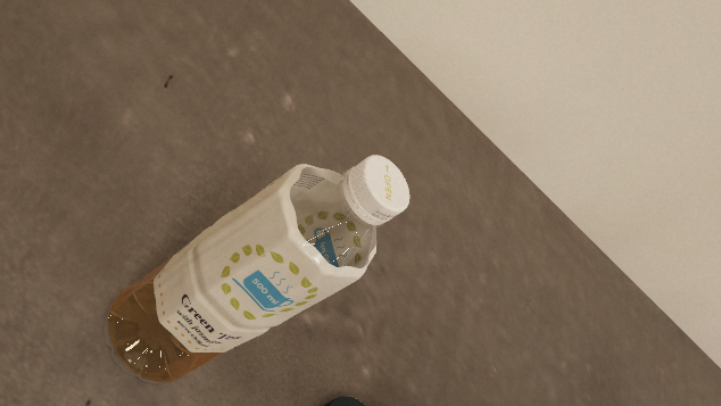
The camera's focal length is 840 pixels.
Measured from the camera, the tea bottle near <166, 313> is 450 mm away.
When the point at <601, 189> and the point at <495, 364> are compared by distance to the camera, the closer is the point at <495, 364>.
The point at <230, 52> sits 689 mm from the camera.
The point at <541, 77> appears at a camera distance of 875 mm.
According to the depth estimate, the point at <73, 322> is 483 mm from the camera.
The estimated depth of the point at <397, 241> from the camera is 731 mm.
